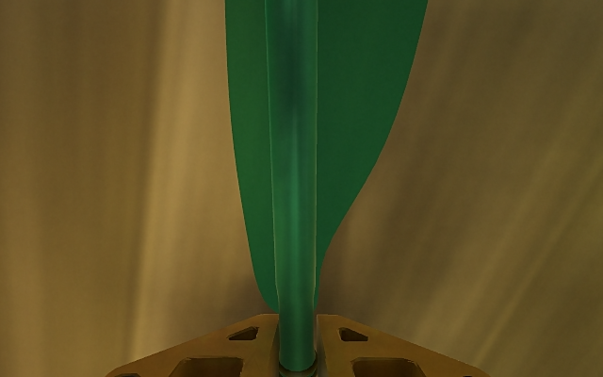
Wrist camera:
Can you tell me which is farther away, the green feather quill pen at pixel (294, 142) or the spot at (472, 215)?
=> the spot at (472, 215)
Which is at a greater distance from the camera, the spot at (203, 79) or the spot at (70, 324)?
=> the spot at (70, 324)
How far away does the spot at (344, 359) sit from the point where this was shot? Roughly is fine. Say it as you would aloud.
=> seven centimetres
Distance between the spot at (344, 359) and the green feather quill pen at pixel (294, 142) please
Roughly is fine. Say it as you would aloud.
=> four centimetres
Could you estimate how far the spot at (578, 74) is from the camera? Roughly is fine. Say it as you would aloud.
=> nine centimetres
